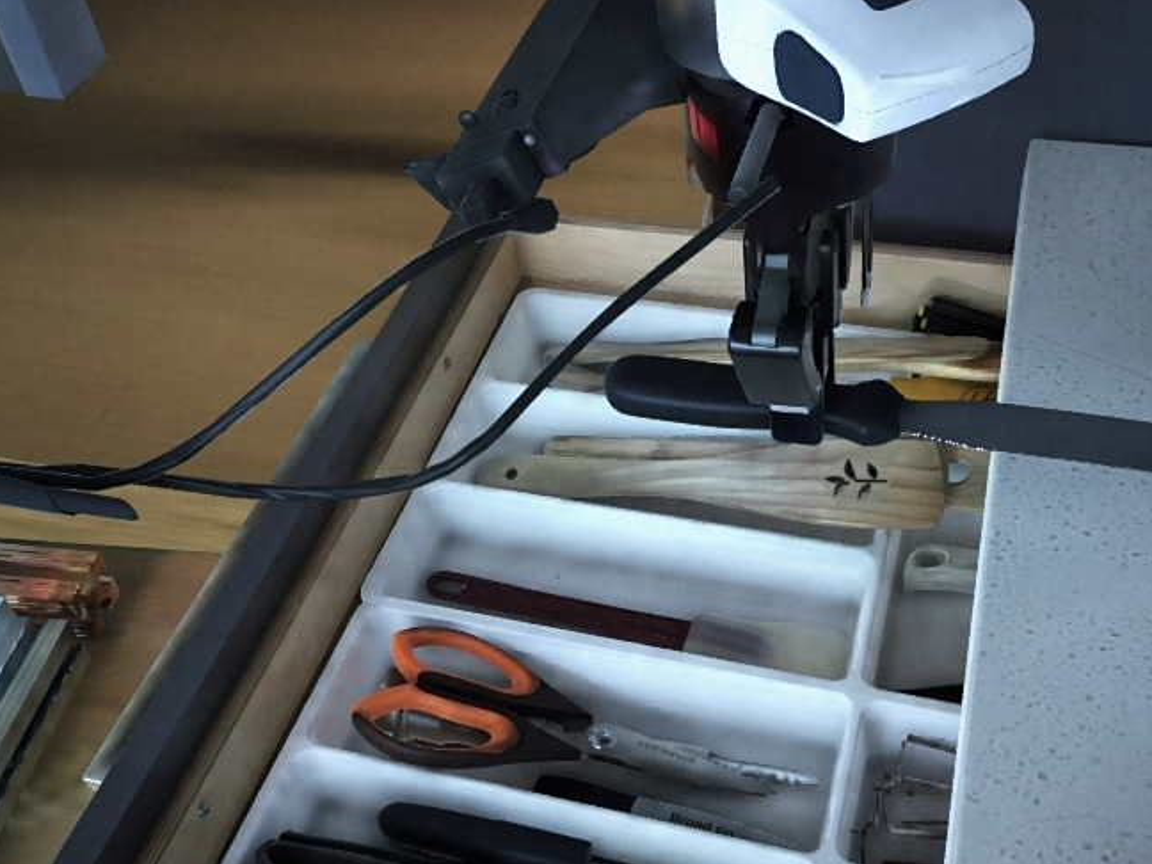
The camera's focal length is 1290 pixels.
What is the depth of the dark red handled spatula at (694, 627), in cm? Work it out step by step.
Real size ~ 25.0 cm
Edge pixels: (428, 578), (844, 656)
Apparent size = sqrt((844 - 428)**2 + (656 - 578)**2) = 423 px
Distance from the camera = focal length * real size / apparent size = 1290 * 25.0 / 423 = 76.2 cm
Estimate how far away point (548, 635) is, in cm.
69.2
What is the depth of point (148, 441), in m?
2.006
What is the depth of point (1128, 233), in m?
0.714
